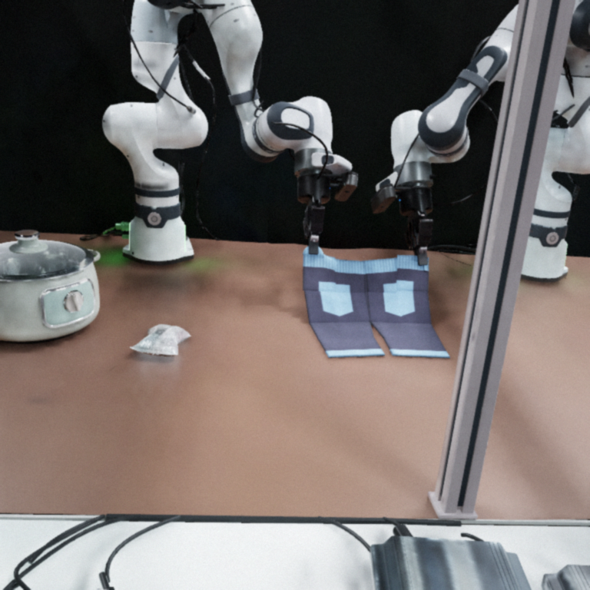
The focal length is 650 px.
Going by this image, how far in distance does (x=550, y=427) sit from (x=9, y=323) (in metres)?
0.971

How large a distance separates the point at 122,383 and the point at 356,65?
1.140 meters

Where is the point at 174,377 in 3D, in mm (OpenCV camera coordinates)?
(-216, 147, 1152)

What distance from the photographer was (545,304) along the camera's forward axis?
1616 millimetres

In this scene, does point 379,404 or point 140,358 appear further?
point 140,358

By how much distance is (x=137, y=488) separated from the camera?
0.868 metres

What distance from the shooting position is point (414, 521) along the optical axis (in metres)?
0.840

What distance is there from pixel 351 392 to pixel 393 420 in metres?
0.104

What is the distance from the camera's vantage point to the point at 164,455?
93.9 cm

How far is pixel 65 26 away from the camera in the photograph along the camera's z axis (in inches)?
68.16

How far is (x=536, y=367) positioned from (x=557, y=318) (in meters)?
0.302

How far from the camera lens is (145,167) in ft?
5.251

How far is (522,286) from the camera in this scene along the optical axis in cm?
172.8

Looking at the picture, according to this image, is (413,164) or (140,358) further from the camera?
(413,164)

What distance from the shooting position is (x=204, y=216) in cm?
191.9

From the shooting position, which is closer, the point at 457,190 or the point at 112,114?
the point at 112,114

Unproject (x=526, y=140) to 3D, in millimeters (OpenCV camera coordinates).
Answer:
(245, -164, 685)
